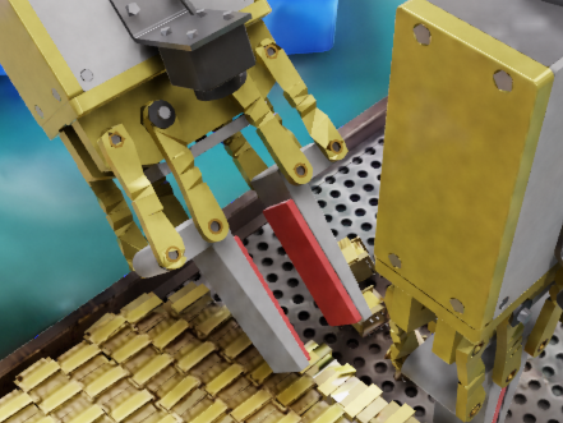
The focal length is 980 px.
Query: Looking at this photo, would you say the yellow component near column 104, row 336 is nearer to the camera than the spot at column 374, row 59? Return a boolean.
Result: True
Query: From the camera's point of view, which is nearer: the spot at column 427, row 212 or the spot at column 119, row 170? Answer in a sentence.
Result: Checking the spot at column 427, row 212 against the spot at column 119, row 170, the one with less depth is the spot at column 427, row 212.
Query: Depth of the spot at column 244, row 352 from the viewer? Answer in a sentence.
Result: The estimated depth of the spot at column 244, row 352 from the camera is 408 mm.
